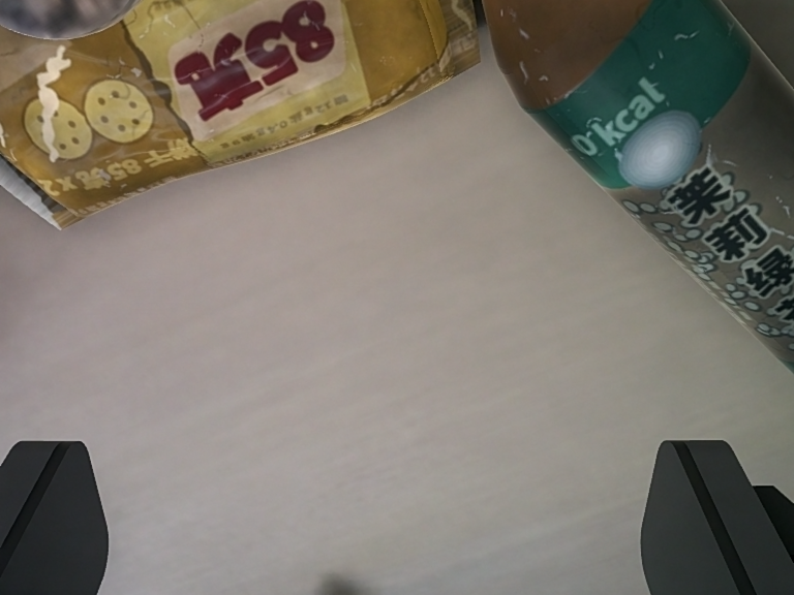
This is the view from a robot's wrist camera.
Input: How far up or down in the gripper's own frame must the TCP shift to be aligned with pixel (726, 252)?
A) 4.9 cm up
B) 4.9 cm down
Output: B)
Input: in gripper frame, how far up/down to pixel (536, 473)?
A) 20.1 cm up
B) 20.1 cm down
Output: B)
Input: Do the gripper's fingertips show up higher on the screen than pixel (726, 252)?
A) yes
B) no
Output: B)
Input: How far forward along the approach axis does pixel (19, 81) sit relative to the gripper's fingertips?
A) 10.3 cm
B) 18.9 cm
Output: B)
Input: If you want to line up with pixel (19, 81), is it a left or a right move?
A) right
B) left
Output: B)
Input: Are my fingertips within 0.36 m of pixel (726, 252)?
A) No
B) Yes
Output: B)
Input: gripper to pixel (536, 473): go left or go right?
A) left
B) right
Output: B)
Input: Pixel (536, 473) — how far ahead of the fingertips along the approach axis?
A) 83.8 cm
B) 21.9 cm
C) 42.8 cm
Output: B)
